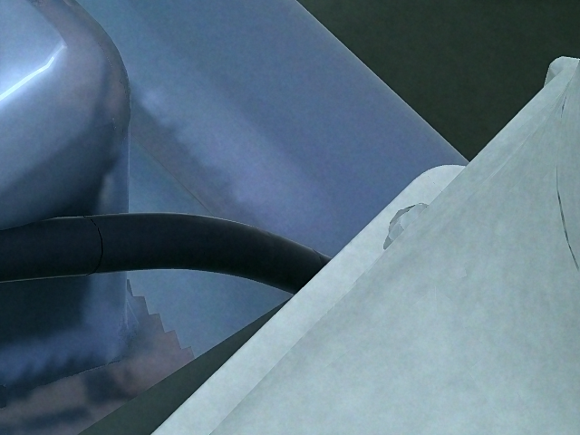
camera proximity the spot at pixel x=222, y=358 vs the spot at pixel x=344, y=313 - The spot at pixel x=344, y=313.
the spot at pixel x=4, y=169 camera range - 46.5 cm.
depth at the spot at pixel x=0, y=186 - 46.6 cm.
the spot at pixel x=575, y=212 depth (from camera) - 30.8 cm.
